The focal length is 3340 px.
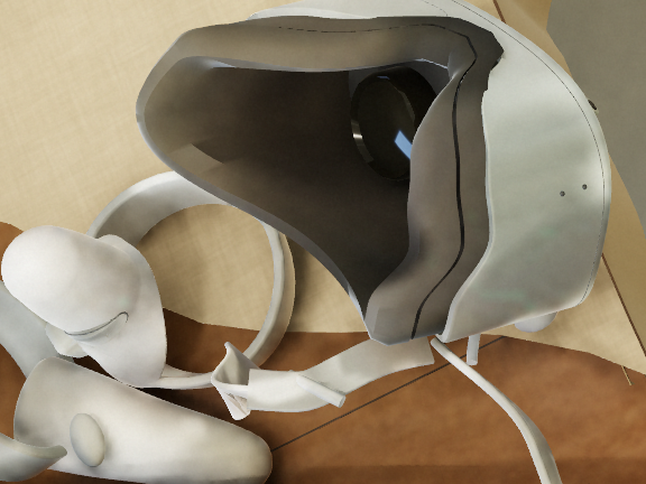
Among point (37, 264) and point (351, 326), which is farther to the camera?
point (351, 326)

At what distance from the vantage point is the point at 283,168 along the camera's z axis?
4.451 ft

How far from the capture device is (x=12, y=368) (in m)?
1.441

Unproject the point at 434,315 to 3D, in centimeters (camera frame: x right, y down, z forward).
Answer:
(4.2, 2.8, 125.4)

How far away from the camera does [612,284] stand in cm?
136.0

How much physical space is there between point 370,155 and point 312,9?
0.073 meters

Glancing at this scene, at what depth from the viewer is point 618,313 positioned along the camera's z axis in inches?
53.37

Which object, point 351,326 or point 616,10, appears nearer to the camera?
point 351,326

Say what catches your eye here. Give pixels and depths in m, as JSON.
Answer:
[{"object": "white vr headset", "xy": [366, 129], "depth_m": 1.366}, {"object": "white vr controller", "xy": [93, 306], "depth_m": 1.335}]

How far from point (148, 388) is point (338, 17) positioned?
0.193 meters

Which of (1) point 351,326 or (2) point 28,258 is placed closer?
(2) point 28,258

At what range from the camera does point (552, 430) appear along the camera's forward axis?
53.31 inches

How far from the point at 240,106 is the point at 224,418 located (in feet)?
0.447

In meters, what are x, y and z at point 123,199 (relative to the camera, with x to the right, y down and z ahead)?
(-0.084, -0.018, 1.411)

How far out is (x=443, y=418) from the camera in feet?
4.497

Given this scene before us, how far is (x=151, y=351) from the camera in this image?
137.4cm

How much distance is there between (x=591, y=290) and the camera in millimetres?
1362
